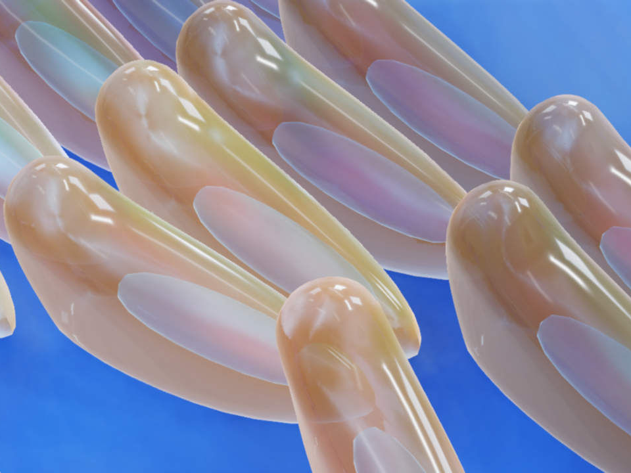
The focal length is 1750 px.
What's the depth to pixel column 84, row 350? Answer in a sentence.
The image puts pixel column 84, row 350 at a depth of 43.5 centimeters.
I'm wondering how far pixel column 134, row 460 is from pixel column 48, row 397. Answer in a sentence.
The real-world distance between pixel column 48, row 397 and pixel column 134, row 460 is approximately 2.9 centimeters.
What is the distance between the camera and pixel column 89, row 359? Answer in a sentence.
Pixel column 89, row 359 has a depth from the camera of 43.3 centimeters.
